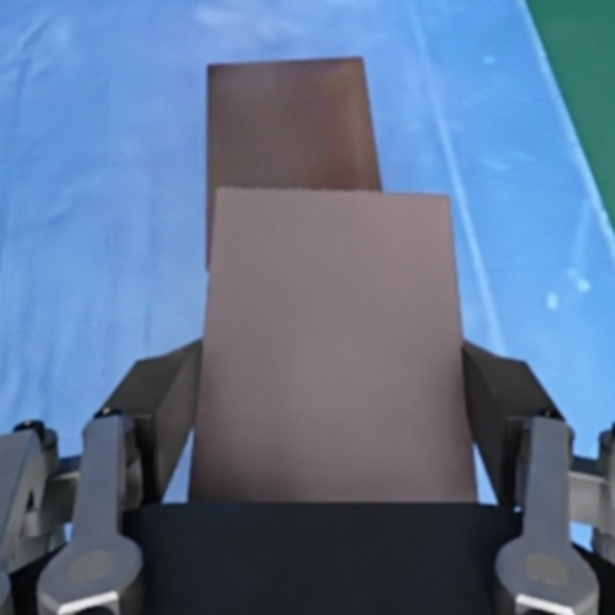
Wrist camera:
> Would the surface at 412,187 be farther from the viewpoint than the surface at 606,448?
yes
> From where the camera stands, is the surface at 281,427 or the surface at 211,69 closer?
the surface at 281,427
> Guess how far the surface at 329,214 is from the lens.
17.0 cm
